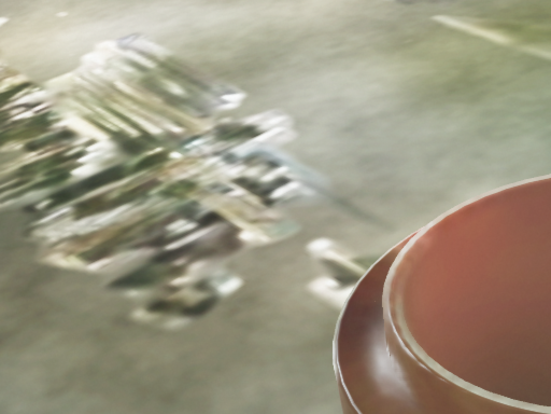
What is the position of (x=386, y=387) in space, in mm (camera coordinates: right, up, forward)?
(29, -46, 322)

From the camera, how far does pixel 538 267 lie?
0.39 m

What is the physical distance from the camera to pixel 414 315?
0.35m

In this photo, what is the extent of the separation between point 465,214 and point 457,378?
0.251 ft

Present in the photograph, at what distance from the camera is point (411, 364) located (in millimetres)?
310

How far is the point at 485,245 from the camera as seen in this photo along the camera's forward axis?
37.5cm

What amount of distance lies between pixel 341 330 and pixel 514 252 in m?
0.07

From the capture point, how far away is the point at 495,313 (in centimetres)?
38.8

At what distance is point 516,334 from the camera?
0.40 metres

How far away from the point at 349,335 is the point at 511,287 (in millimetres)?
68

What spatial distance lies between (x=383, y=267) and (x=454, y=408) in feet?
0.26

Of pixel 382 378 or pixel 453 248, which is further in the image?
pixel 453 248

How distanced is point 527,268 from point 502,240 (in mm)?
15

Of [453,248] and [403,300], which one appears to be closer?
[403,300]

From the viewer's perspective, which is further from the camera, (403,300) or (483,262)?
(483,262)

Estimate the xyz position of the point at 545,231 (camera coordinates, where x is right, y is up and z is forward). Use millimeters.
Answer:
(82, -7, 380)

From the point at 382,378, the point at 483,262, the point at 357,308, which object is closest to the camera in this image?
the point at 382,378

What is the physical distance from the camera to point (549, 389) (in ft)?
1.34

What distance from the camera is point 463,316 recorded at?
380 millimetres

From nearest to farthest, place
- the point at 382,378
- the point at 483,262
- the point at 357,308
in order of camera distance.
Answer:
the point at 382,378 → the point at 357,308 → the point at 483,262

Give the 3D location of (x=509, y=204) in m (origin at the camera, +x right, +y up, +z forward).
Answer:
(0.069, 0.001, 0.372)

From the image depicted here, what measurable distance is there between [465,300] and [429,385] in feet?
0.26

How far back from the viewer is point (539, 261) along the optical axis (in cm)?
38.5
